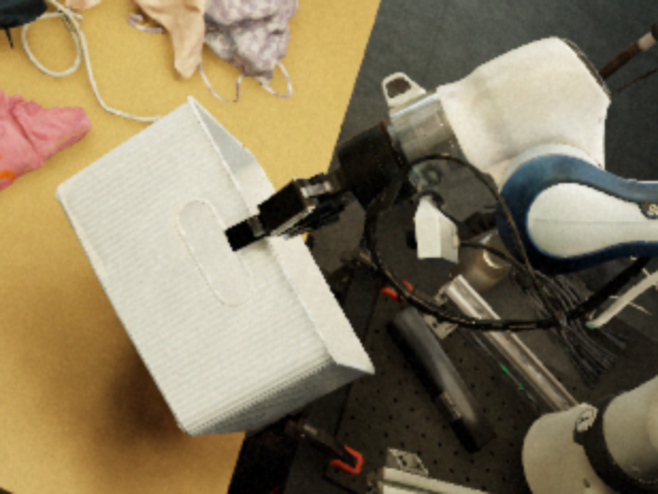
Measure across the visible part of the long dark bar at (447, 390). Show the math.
Real size ≈ 19.9 cm
Opposite edges: (397, 315), (485, 446)
Size in the image = √((485 − 397)² + (446 − 315)²) = 158 px
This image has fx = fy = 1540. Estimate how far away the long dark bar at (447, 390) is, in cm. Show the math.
Depth = focal length × real size / size in the image = 1540 × 19.9 / 158 = 194.0 cm
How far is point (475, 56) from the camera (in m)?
3.28
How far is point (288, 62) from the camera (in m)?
2.06
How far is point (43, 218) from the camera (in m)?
1.81
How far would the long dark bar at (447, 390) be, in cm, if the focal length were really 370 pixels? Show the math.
Depth = focal length × real size / size in the image = 370 × 19.9 / 158 = 46.6 cm
